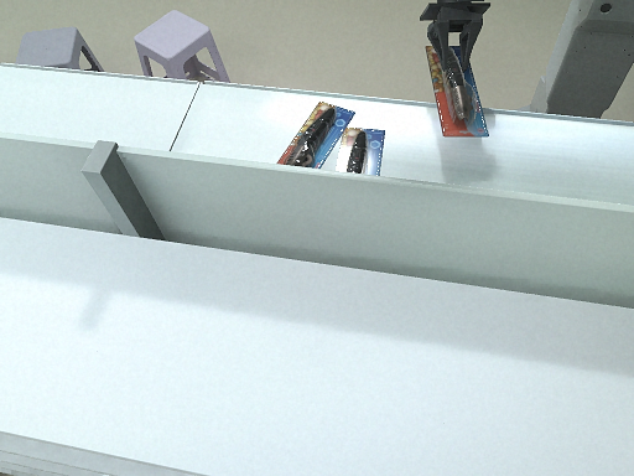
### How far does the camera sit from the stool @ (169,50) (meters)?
2.513

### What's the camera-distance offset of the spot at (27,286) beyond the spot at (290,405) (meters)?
0.121

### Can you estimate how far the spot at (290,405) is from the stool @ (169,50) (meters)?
2.214

